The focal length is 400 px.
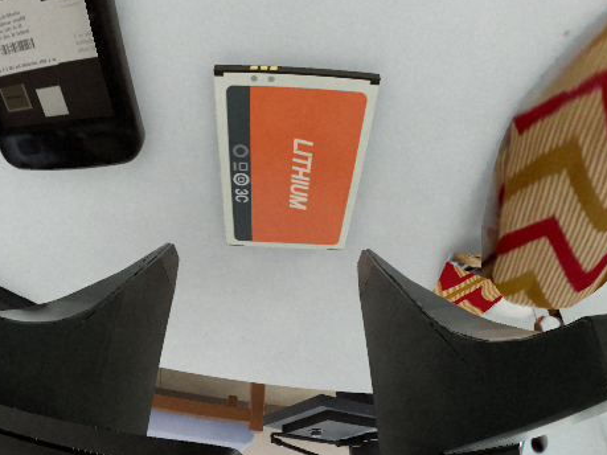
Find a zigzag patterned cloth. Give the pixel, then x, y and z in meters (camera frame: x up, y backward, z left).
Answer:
(599, 131), at (0.030, -0.102, -0.096)

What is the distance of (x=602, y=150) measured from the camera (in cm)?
10.2

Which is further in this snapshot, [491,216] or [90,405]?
[491,216]

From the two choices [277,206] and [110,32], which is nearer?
[110,32]

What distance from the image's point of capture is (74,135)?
12.9cm

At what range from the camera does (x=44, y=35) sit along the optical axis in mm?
103

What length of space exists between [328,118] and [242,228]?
6.6cm

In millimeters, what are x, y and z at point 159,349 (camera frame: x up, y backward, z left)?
(-43, -128, 50)

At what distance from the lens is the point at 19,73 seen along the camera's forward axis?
0.112m

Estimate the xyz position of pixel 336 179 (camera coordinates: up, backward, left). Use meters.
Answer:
(0.019, -0.156, -0.013)

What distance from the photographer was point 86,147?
5.25 inches

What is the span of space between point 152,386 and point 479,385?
104mm

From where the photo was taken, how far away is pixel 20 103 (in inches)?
4.77

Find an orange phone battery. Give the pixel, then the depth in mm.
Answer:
(307, 199), 163 mm

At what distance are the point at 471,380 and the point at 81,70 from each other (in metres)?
0.143

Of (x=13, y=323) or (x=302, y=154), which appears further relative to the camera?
(x=302, y=154)

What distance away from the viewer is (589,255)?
12.9 centimetres

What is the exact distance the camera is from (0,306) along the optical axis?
21.5cm

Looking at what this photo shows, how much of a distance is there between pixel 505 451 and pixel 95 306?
0.099m
